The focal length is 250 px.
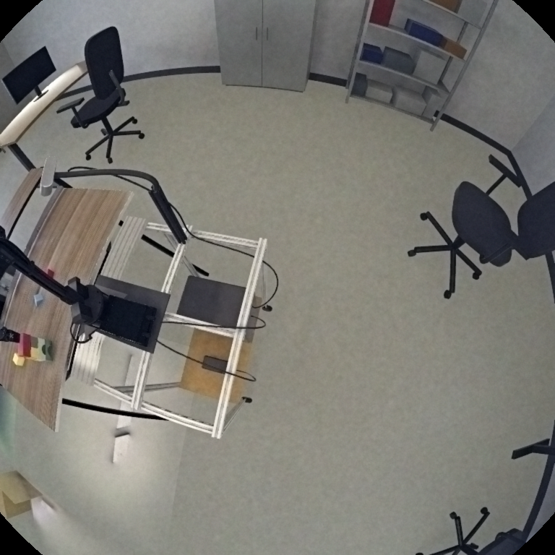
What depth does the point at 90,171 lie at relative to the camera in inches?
13.53

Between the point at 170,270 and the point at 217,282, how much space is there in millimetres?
268

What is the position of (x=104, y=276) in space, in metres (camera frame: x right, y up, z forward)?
(-0.480, 0.003, 0.581)

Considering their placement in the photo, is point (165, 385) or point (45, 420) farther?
point (165, 385)

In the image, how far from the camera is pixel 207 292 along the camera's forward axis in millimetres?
846

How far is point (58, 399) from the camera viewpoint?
45.3cm

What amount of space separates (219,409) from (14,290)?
2.858 feet

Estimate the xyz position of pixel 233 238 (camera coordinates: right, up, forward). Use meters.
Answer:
(-0.118, 0.104, 0.663)

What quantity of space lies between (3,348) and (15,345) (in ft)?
0.29

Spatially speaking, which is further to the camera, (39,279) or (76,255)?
(76,255)

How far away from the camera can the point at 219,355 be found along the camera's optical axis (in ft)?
3.46

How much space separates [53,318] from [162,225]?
45.5cm

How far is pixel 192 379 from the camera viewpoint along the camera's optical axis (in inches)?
39.76

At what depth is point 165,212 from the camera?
493 millimetres

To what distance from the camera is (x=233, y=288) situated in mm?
855

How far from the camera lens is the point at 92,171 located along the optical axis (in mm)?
345

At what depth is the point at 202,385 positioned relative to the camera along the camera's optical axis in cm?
100.2

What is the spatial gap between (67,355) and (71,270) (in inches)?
10.20

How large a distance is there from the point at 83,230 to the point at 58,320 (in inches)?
11.96

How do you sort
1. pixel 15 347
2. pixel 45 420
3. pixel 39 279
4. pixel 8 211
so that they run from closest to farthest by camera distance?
pixel 39 279, pixel 45 420, pixel 15 347, pixel 8 211

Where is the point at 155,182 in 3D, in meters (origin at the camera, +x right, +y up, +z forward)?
(-0.232, 0.181, 0.415)

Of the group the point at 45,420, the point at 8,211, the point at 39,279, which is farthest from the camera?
the point at 8,211

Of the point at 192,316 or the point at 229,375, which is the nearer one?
the point at 229,375
